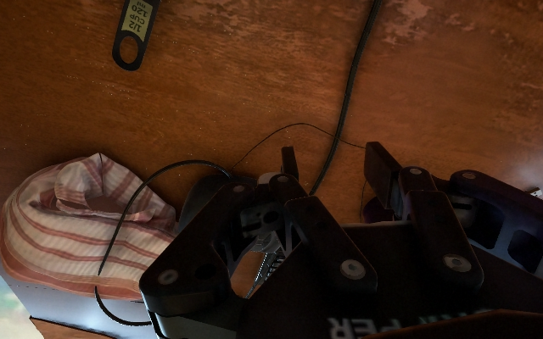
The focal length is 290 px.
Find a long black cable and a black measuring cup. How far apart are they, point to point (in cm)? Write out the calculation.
Long black cable: at (340, 125), depth: about 29.5 cm
Black measuring cup: at (137, 19), depth: about 19.8 cm
Difference across the image: about 17.1 cm
Depth difference = 29.5 - 19.8 = 9.7 cm
Distance = sqrt(difference across the image^2 + depth difference^2) = sqrt(17.1^2 + 9.7^2) = 19.7 cm
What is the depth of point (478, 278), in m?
0.068
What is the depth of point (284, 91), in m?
0.275
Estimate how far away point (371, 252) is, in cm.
8.6
